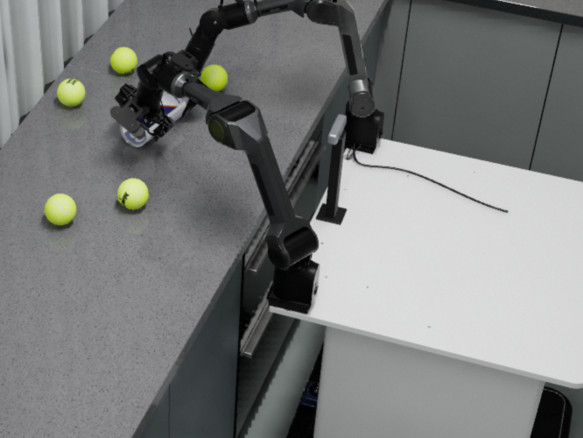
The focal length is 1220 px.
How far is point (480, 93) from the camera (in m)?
3.704
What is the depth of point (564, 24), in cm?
348.3
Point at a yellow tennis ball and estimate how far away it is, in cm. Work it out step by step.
Position in the image: (122, 58)
Edge pixels: (110, 60), (137, 60)
Apparent size = 137 − 110 = 27 px
True size ≈ 6.7 cm
Depth = focal length × true size / apparent size = 1220 × 6.7 / 27 = 302.7 cm
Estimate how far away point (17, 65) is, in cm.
286.5
